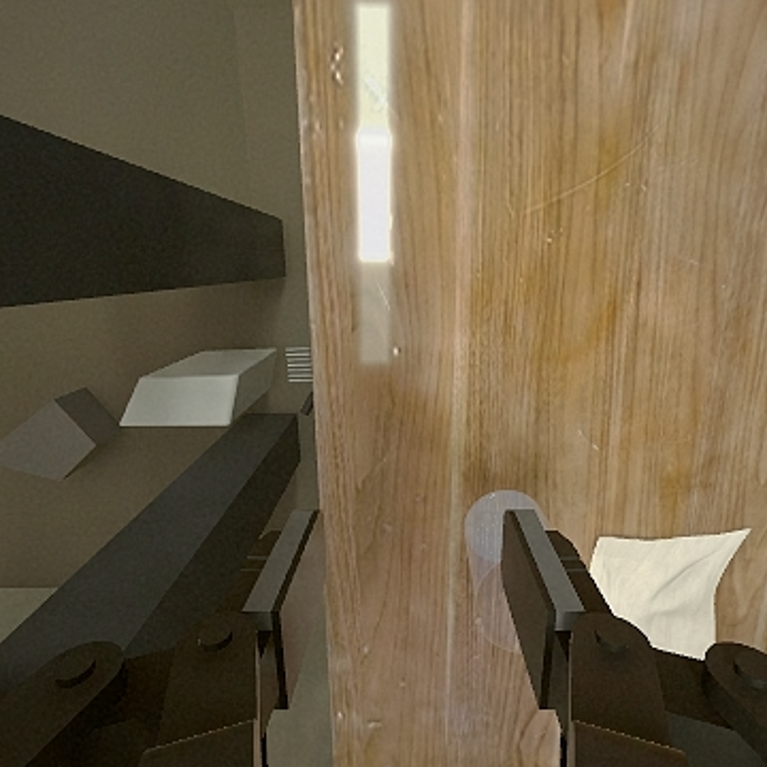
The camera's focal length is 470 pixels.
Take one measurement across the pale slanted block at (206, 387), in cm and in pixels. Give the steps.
Real size ≈ 30.5 cm
Endpoints: (134, 387), (267, 387)
Size in pixels = 267 - 134 = 133 px
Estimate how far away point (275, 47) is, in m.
1.06
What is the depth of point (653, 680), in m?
0.07
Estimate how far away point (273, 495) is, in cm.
103.9
